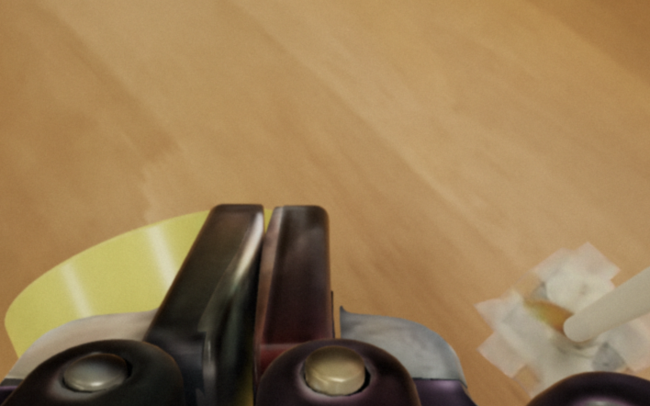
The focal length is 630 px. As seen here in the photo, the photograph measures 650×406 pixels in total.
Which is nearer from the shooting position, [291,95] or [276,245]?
[276,245]

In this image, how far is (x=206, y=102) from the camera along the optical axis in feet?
0.797

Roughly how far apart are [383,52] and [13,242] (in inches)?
6.08

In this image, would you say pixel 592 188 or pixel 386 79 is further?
pixel 386 79

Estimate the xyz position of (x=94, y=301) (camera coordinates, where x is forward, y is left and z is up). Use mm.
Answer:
(134, 49, -21)

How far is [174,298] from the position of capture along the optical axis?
0.205ft

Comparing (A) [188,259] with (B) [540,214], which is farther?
(B) [540,214]

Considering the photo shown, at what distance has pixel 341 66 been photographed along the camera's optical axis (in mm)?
237

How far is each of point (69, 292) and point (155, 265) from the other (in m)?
0.019

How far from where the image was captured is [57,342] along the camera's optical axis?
0.061m

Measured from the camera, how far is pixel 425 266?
19.9 cm

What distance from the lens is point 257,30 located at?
0.252 m

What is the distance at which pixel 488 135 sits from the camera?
0.698 feet

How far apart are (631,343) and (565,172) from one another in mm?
56

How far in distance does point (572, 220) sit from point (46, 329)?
15.1 centimetres

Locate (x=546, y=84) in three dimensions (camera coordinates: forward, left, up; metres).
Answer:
(0.216, -0.077, 0.041)

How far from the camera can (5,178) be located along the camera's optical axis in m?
0.247
